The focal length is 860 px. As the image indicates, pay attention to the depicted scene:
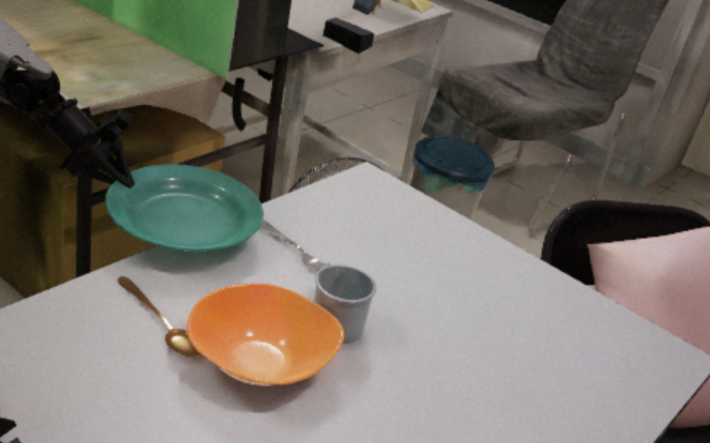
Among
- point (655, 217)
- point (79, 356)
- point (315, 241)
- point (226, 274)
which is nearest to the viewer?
point (79, 356)

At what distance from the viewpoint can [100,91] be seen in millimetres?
1799

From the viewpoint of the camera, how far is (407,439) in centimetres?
110.1

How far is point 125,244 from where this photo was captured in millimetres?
2294

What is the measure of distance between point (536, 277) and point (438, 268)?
0.576 feet

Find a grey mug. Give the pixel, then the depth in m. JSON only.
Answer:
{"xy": [347, 297], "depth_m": 1.286}

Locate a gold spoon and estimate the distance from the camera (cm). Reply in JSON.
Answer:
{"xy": [179, 345], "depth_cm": 117.0}

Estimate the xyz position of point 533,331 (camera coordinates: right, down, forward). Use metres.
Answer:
(0.280, 0.172, 1.347)

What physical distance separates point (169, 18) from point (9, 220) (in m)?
0.709

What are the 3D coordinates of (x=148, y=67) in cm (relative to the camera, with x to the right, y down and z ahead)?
(-46.6, -34.7, 194.1)

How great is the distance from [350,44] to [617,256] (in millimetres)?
966

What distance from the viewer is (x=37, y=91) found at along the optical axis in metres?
1.340

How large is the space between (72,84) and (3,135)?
1.617ft

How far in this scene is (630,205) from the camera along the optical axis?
5.943 ft

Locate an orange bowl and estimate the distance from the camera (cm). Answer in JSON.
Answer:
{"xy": [283, 344], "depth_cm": 120.1}

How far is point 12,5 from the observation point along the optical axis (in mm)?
2109

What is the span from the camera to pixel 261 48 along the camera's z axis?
2073mm

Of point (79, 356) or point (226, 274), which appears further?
point (226, 274)

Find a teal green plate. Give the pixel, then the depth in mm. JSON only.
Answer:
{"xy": [166, 192], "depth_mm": 1438}

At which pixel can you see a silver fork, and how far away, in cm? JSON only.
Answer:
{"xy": [312, 260], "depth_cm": 139.4}

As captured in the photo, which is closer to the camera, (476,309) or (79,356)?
(79,356)

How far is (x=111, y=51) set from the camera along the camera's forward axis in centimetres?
198.0
